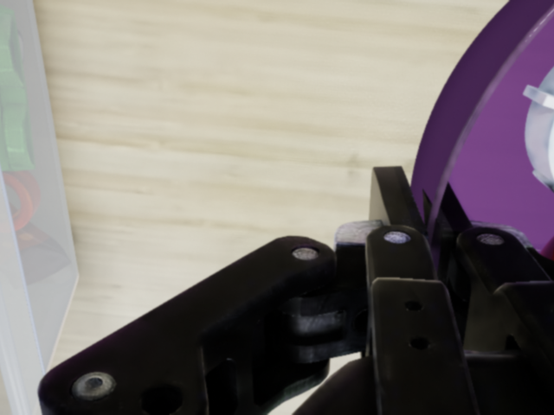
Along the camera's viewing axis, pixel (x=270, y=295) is 11.1 centimetres out.
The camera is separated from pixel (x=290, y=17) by 37.0 centimetres.
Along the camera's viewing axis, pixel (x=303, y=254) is 12.2 centimetres out.
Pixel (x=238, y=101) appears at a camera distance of 39.3 centimetres.
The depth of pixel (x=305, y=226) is 43.3 centimetres.
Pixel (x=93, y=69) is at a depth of 38.4 centimetres.
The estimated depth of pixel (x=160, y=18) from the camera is 37.0 centimetres.
